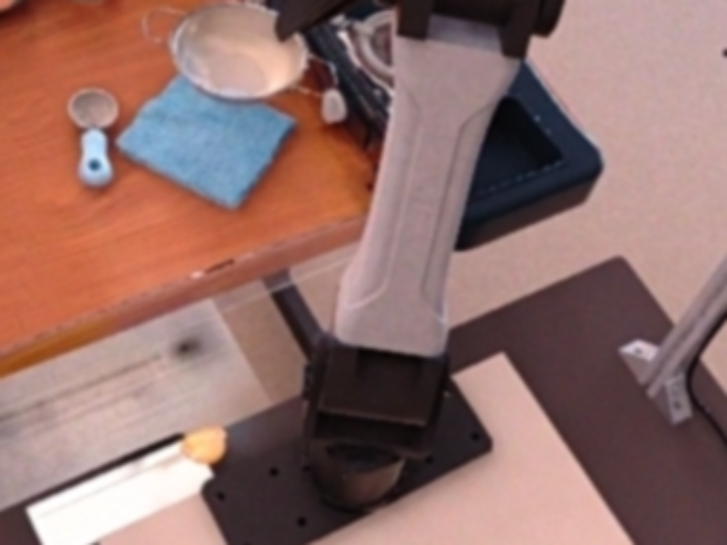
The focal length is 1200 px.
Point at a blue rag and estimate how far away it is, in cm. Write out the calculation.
Location: (231, 135)
Edges: (144, 103), (267, 167)
Apparent size = √((267 − 144)² + (167 − 103)²) = 139 px
Real size ≈ 11.0 cm
Distance = focal length × real size ÷ apparent size = 1200 × 11.0 ÷ 139 = 95.0 cm
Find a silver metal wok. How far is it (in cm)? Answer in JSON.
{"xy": [231, 32], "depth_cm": 91.1}
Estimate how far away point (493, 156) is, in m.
0.989
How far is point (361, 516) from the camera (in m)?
0.805
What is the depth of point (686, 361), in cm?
88.8
